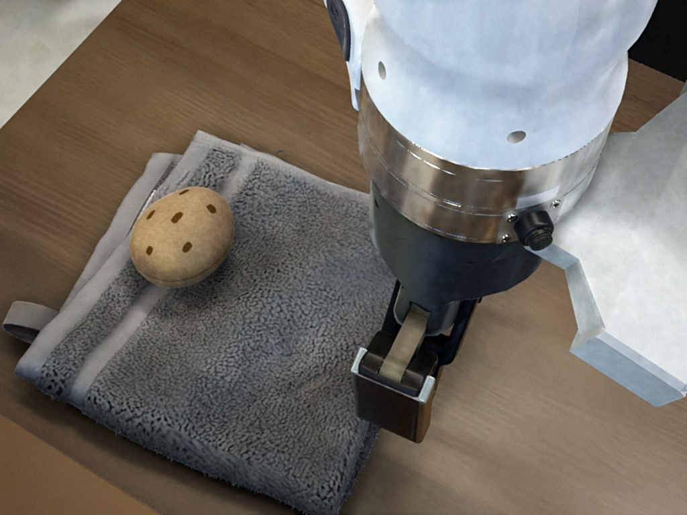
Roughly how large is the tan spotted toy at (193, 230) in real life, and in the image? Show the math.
Physical size ~ 5.5 cm
Edge pixels: (136, 268), (230, 206)
Size in the image = sqrt((230 - 136)**2 + (268 - 206)**2) = 113 px
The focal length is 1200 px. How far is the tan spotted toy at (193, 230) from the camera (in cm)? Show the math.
Distance = focal length * physical size / size in the image = 1200 * 5.5 / 113 = 58.4 cm
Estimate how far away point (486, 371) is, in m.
0.601
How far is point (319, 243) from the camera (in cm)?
60.6
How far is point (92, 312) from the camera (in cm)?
59.1
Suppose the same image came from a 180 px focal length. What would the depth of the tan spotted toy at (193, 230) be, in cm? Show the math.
Distance = focal length * physical size / size in the image = 180 * 5.5 / 113 = 8.8 cm
